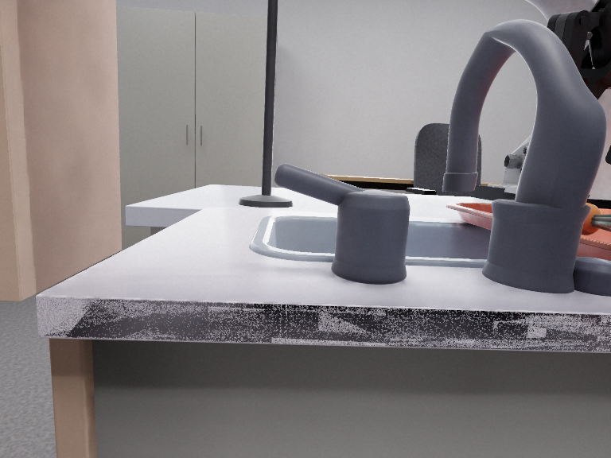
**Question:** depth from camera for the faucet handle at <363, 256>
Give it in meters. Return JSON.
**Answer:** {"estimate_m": 0.179}

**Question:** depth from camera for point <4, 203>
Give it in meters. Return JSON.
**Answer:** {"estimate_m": 0.131}

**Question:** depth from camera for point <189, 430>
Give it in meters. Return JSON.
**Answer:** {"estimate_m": 0.171}

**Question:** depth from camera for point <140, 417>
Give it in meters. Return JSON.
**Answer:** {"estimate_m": 0.168}

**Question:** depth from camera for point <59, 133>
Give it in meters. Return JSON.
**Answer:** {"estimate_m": 0.155}

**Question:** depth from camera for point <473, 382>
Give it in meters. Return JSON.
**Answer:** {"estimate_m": 0.173}

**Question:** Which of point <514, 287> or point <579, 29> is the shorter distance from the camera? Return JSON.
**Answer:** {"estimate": "point <514, 287>"}

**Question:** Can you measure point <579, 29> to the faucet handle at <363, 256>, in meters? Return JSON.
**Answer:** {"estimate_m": 0.230}

